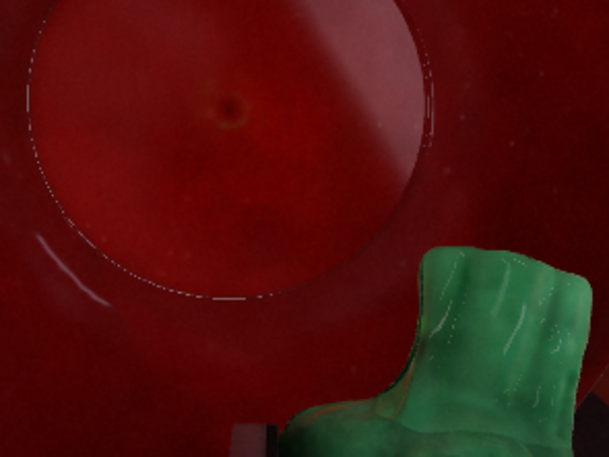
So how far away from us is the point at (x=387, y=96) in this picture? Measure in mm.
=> 250 mm
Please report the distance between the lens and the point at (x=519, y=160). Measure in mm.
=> 239 mm
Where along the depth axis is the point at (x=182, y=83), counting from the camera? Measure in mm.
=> 248 mm
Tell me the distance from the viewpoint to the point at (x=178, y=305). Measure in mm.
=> 258 mm
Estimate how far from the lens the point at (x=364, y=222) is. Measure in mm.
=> 257 mm
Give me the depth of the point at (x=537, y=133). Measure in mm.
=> 235 mm
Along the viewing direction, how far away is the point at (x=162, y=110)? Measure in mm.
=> 249 mm
